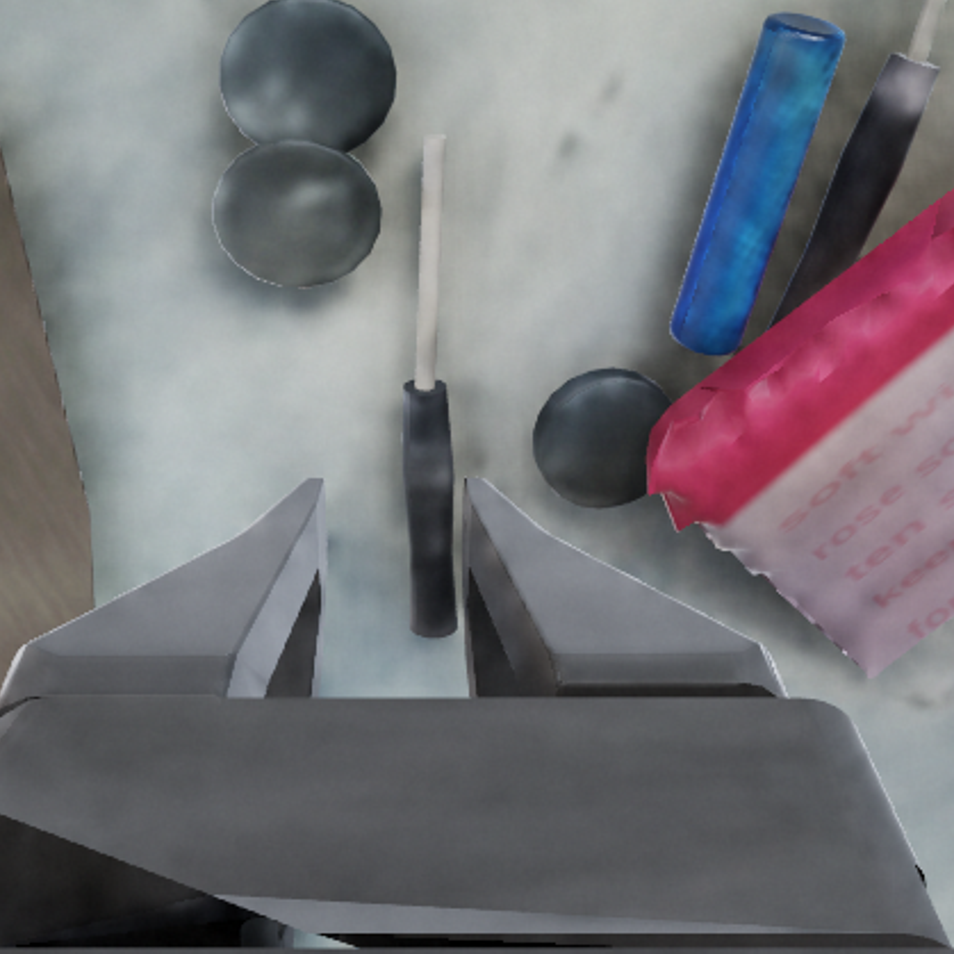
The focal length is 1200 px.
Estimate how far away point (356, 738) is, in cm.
9.4
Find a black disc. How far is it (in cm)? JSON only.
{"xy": [577, 438], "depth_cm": 17.3}
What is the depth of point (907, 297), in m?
0.146
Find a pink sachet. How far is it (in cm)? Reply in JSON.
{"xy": [911, 379], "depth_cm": 15.3}
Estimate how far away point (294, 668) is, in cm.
15.8
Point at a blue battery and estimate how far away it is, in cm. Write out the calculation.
Position in the image: (700, 315)
Edge pixels: (697, 352), (809, 16)
Apparent span = √((809 - 697)² + (352 - 16)²) = 354 px
True span ≈ 4.3 cm
Distance = focal length × true span / apparent span = 1200 × 4.3 / 354 = 14.6 cm
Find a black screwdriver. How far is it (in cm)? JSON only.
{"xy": [429, 513], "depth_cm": 17.7}
